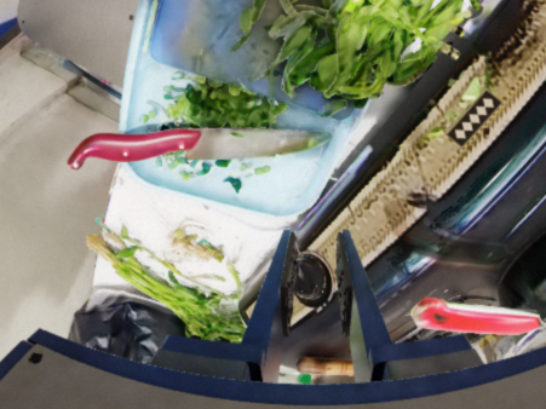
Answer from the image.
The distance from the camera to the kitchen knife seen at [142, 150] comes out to 23.9 centimeters.
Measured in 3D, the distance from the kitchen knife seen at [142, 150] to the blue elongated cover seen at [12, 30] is 89.7 centimeters.
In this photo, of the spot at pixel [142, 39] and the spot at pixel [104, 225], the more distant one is the spot at pixel [104, 225].
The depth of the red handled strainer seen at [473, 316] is 14.6 centimeters.
